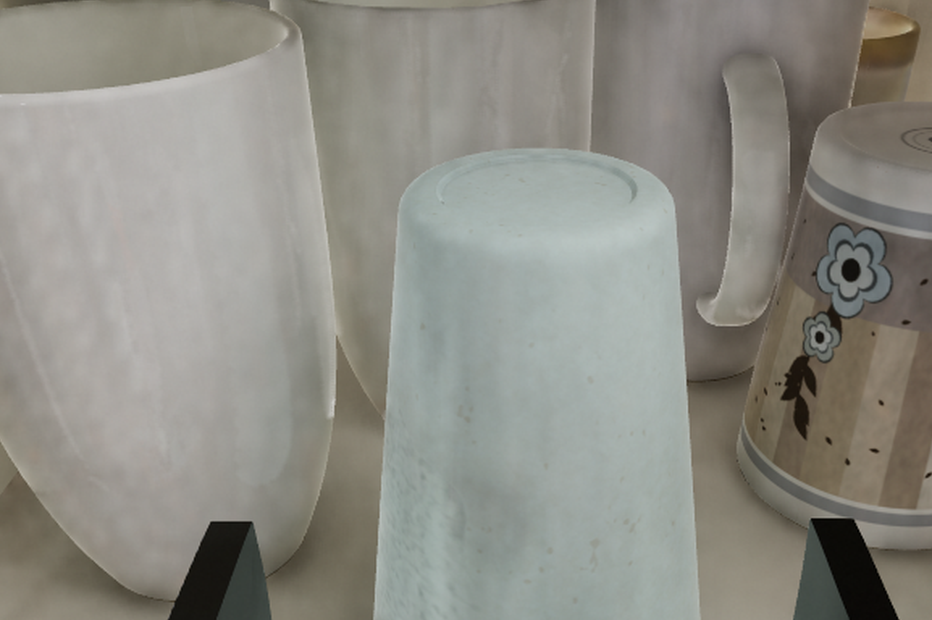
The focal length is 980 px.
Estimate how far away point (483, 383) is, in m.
0.183
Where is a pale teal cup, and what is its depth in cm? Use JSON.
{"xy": [546, 573], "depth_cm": 20.1}
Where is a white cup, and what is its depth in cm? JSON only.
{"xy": [168, 331], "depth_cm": 21.7}
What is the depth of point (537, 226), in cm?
17.5
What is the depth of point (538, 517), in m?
0.194
